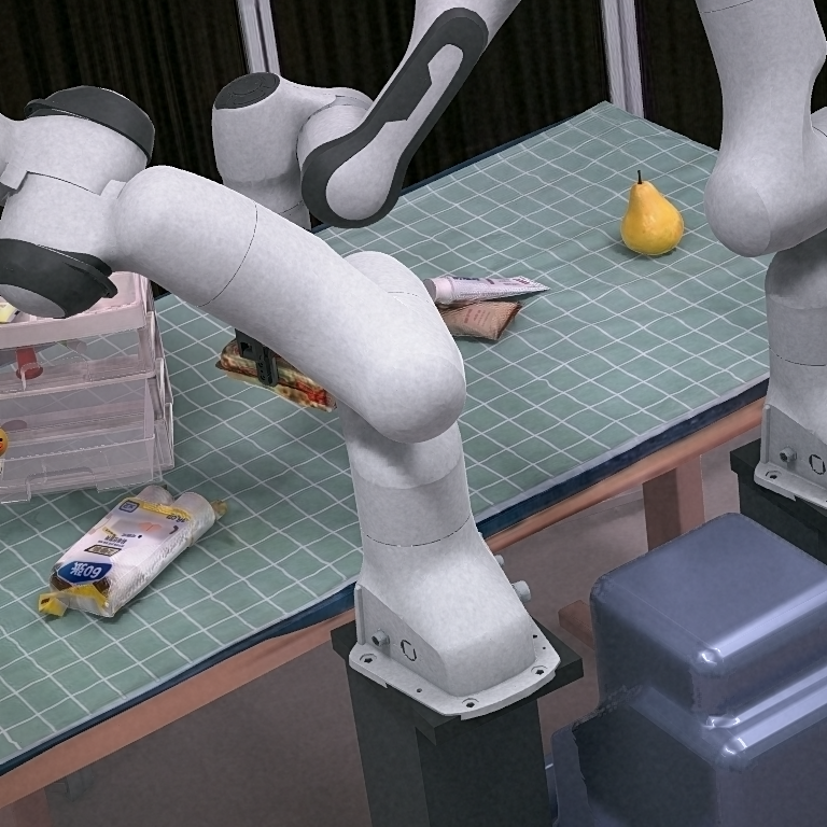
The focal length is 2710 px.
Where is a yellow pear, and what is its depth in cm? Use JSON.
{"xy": [647, 223], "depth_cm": 334.0}
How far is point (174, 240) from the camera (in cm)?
239.3
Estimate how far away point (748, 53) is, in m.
2.665
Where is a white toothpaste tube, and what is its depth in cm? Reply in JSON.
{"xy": [506, 286], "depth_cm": 328.4}
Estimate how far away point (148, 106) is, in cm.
349.2
